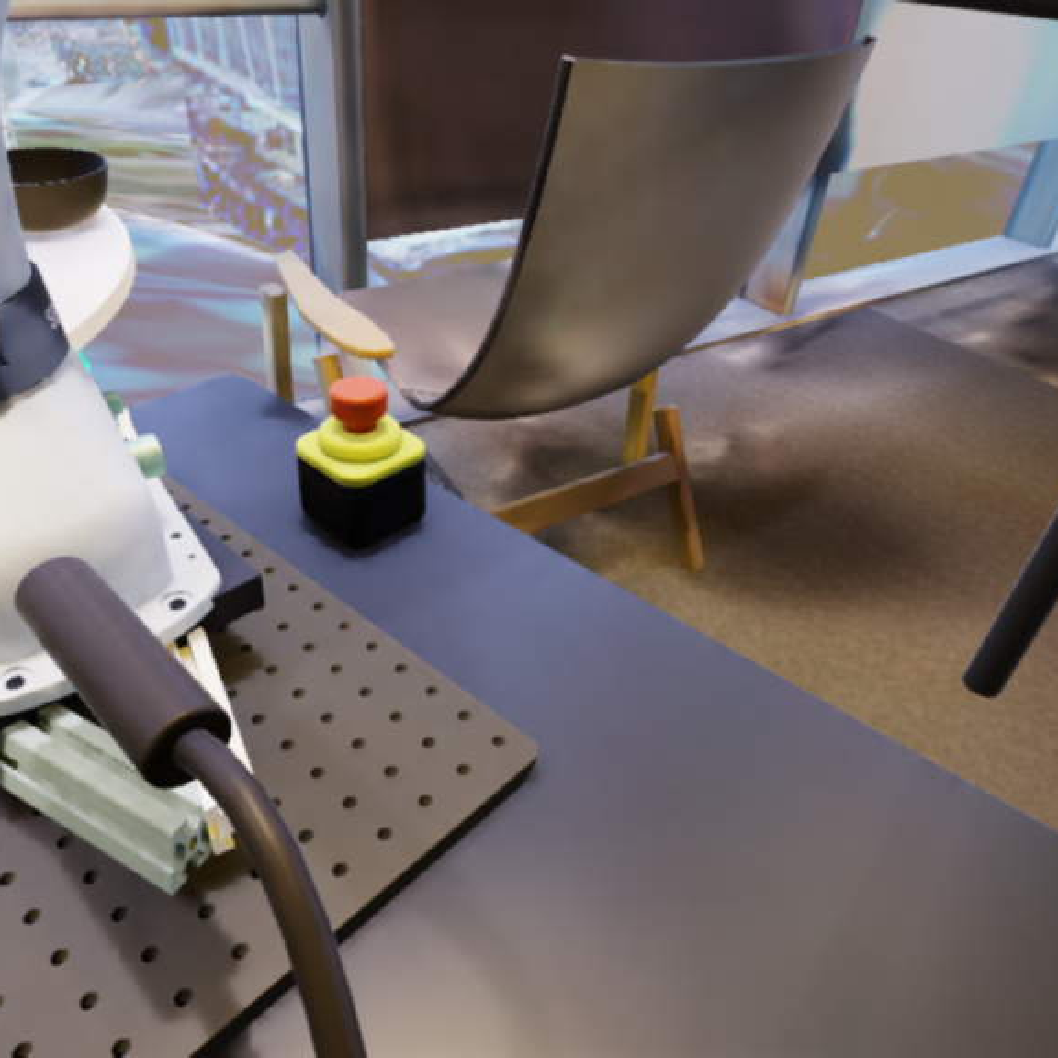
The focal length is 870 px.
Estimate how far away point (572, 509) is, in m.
1.565
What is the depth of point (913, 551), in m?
1.840
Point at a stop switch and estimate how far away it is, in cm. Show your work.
Pixel: (373, 483)
Endpoints: (330, 415), (393, 533)
Apparent span = √((393 - 330)² + (533 - 415)²) = 134 px
True span ≈ 9.1 cm
Distance = focal length · true span / apparent span = 870 · 9.1 / 134 = 59.1 cm
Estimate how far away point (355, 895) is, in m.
0.379
